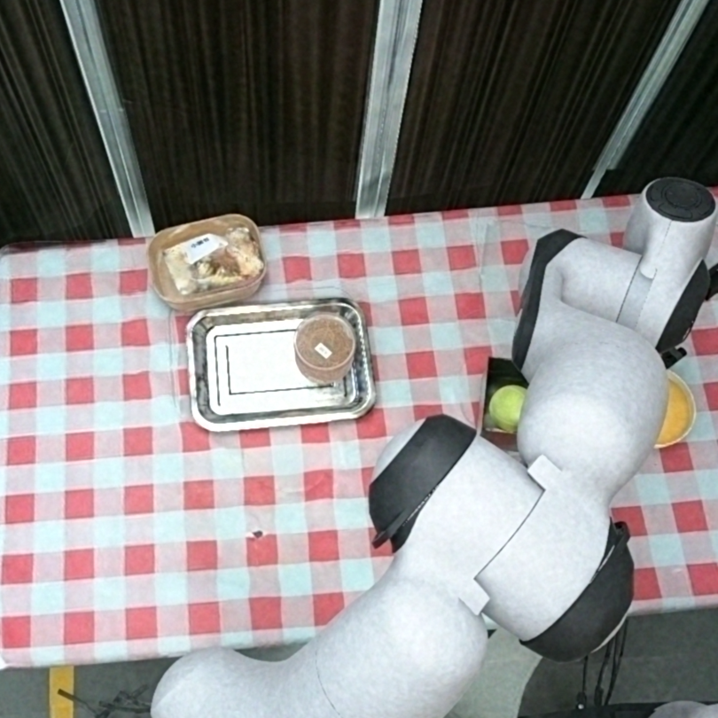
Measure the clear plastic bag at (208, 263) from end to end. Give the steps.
Physical size ≈ 13.7 cm
Opposite edges: (170, 273), (260, 251)
Apparent size = √((260 − 170)² + (273 − 251)²) = 93 px
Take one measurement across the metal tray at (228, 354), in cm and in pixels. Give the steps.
Physical size ≈ 25.7 cm
Opposite edges: (188, 372), (371, 356)
Apparent size = √((371 − 188)² + (372 − 356)²) = 184 px
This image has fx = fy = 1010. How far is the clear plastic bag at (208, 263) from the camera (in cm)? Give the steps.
Distance from the camera = focal length × physical size ÷ apparent size = 1010 × 13.7 ÷ 93 = 148.8 cm
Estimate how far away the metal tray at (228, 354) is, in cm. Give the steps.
Distance from the camera = focal length × physical size ÷ apparent size = 1010 × 25.7 ÷ 184 = 141.1 cm
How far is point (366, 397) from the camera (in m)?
1.395
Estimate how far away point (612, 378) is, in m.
0.782
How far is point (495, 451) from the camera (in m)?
0.779
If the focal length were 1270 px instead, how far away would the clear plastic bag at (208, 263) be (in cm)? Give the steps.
Distance from the camera = focal length × physical size ÷ apparent size = 1270 × 13.7 ÷ 93 = 187.1 cm
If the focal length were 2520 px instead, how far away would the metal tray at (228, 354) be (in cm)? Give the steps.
Distance from the camera = focal length × physical size ÷ apparent size = 2520 × 25.7 ÷ 184 = 352.0 cm
